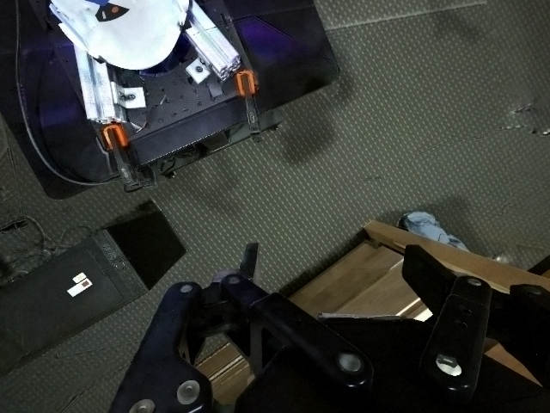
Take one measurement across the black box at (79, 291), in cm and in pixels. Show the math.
Physical span ~ 23.2 cm
Opposite edges: (58, 255), (97, 322)
Span in the image = sqrt((97 - 58)**2 + (322 - 255)**2) = 78 px
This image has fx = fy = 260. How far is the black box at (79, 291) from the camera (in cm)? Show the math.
Distance = focal length * physical span / span in the image = 260 * 23.2 / 78 = 77.3 cm
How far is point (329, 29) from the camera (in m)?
1.221
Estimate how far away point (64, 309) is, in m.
0.793
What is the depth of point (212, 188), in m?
1.247
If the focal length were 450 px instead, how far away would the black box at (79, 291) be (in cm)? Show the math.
Distance = focal length * physical span / span in the image = 450 * 23.2 / 78 = 133.8 cm
